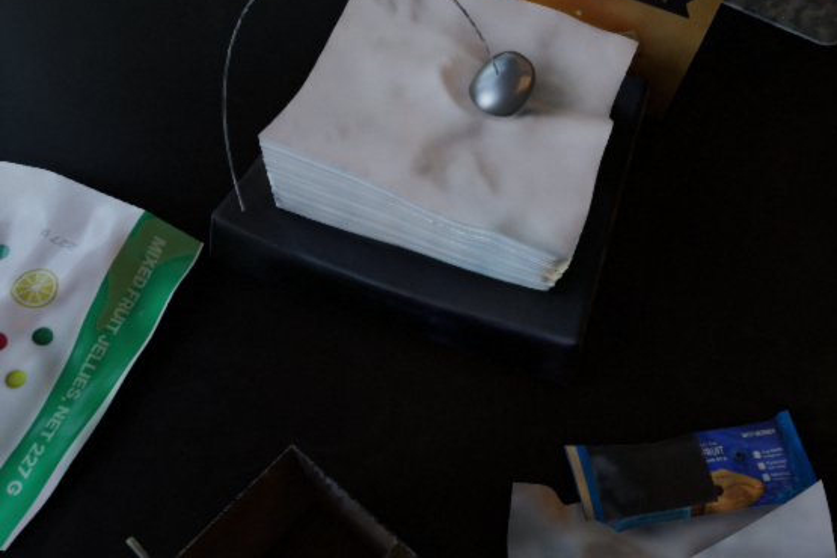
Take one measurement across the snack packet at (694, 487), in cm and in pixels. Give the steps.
Actual size ≈ 4.4 cm
Edge pixels: (685, 434), (699, 516)
Size in the image = √((699 - 685)² + (516 - 434)²) = 83 px
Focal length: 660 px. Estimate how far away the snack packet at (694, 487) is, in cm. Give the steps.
Distance from the camera = focal length · actual size / size in the image = 660 · 4.4 / 83 = 35.0 cm
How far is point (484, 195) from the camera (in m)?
0.345
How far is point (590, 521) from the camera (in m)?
0.346
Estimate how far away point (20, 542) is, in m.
0.317
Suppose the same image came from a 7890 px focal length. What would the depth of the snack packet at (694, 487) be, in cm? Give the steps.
Distance from the camera = focal length · actual size / size in the image = 7890 · 4.4 / 83 = 418.3 cm
